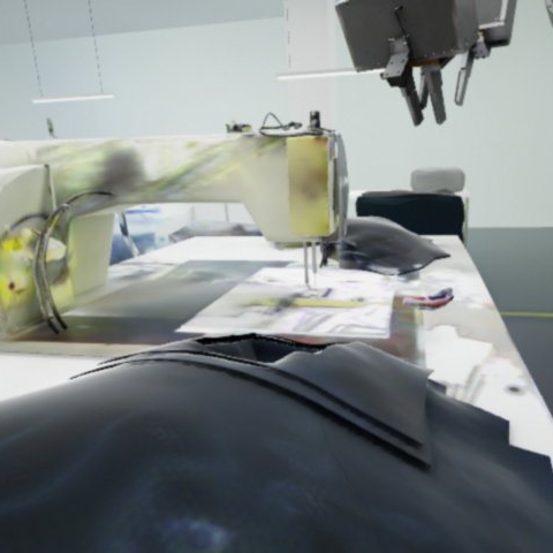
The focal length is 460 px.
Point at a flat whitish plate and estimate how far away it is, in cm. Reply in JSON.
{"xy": [243, 308], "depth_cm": 82.4}
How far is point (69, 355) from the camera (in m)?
0.658
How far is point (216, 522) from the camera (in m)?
0.176
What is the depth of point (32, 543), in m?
0.147
